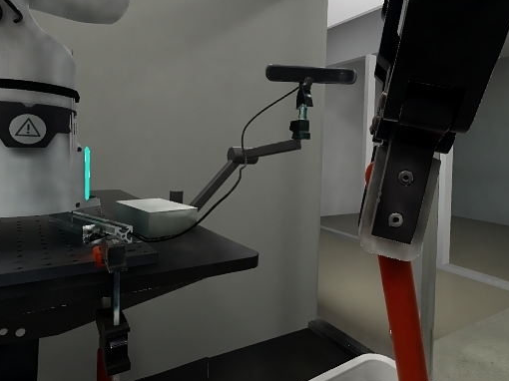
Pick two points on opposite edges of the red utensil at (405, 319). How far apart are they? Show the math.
Physical size: about 1.1 cm
Opposite edges: (389, 322), (420, 317)
Size in pixels = sqrt((420 - 389)^2 + (322 - 317)^2) = 31 px
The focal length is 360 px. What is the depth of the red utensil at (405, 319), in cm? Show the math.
Distance = focal length * physical size / size in pixels = 360 * 1.1 / 31 = 12.8 cm
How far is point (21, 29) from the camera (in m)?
0.45
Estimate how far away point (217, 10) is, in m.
1.79
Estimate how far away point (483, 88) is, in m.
0.09
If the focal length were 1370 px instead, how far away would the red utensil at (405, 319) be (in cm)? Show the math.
Distance = focal length * physical size / size in pixels = 1370 * 1.1 / 31 = 48.6 cm
